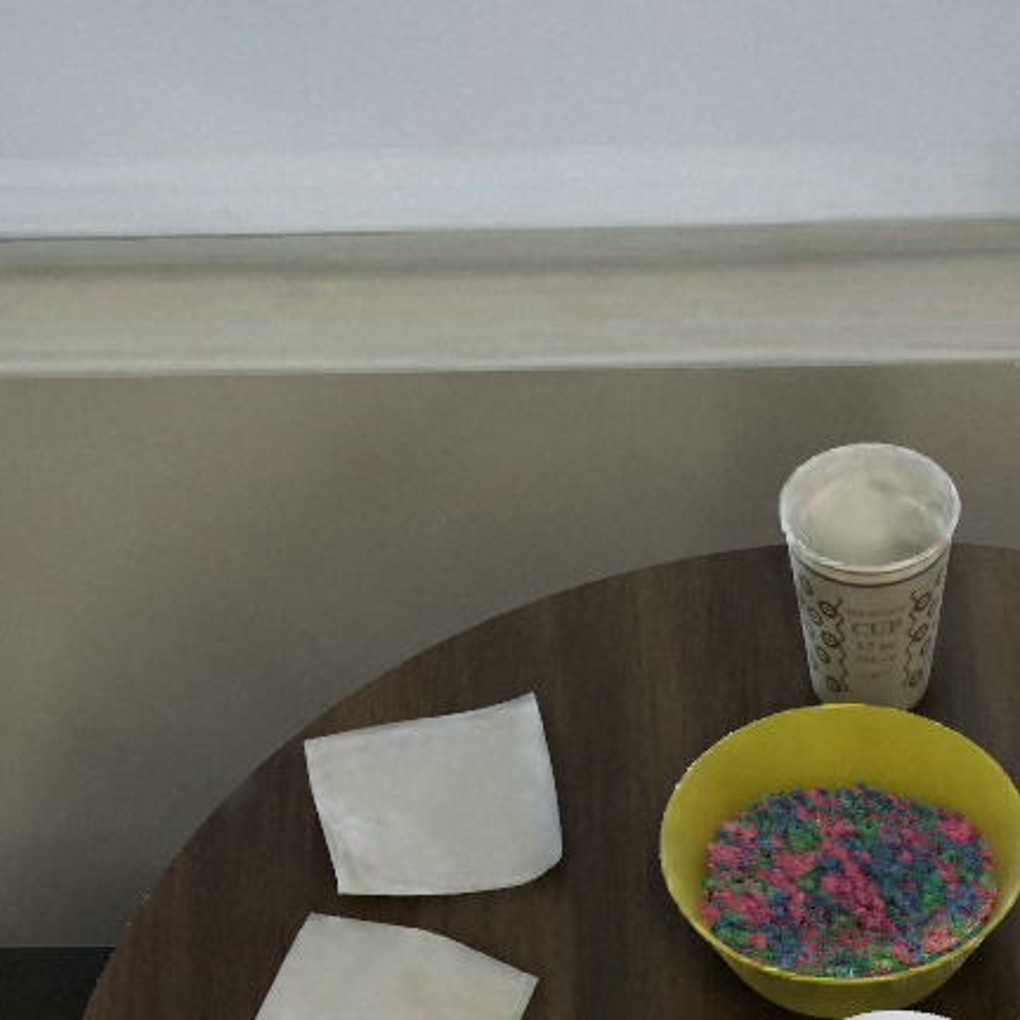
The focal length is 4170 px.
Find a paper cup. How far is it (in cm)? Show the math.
Position in the image: (862, 548)
Endpoints: (793, 567), (943, 582)
Size in the image = √((943 - 793)² + (582 - 567)²) = 151 px
Physical size ≈ 7.5 cm
Distance from the camera = focal length · physical size / size in the image = 4170 · 7.5 / 151 = 207.1 cm
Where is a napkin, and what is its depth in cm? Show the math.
Position in the image: (466, 803)
Endpoints: (323, 831), (554, 782)
Size in the image = √((554 - 323)² + (831 - 782)²) = 236 px
Physical size ≈ 11.7 cm
Distance from the camera = focal length · physical size / size in the image = 4170 · 11.7 / 236 = 206.7 cm
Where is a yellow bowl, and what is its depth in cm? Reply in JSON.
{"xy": [714, 799], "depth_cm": 202.5}
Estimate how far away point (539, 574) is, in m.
2.72
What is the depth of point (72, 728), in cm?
283.9
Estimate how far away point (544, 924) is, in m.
2.03
